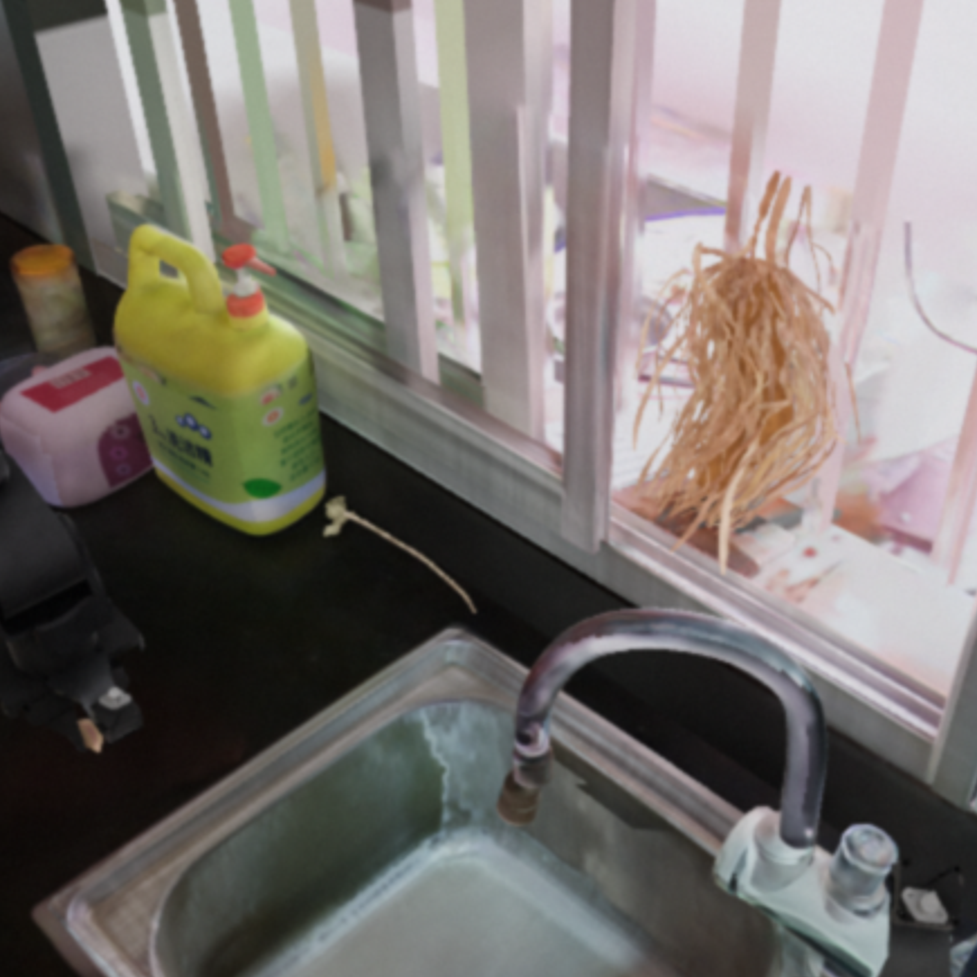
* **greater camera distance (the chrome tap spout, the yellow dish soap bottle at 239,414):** the yellow dish soap bottle
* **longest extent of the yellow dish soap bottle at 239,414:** 0.29 meters
